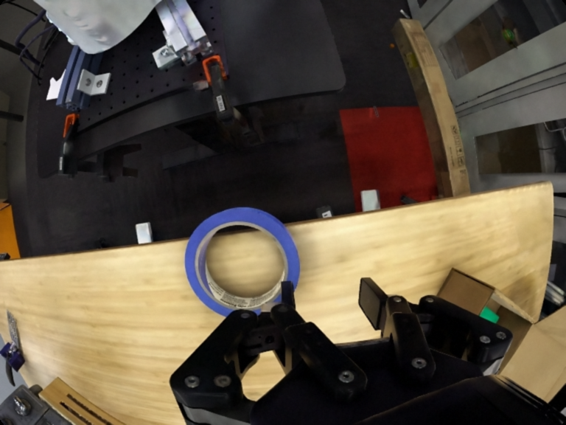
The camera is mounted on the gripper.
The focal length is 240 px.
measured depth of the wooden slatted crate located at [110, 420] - 23.8 centimeters
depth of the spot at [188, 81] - 28.0 centimeters
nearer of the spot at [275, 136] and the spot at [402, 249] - the spot at [402, 249]
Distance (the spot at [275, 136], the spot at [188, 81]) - 67.0 centimeters
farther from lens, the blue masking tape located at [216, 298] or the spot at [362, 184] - the spot at [362, 184]
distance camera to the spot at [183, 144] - 101.8 centimeters
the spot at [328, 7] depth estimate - 94.5 centimeters
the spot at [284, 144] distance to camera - 102.3 centimeters
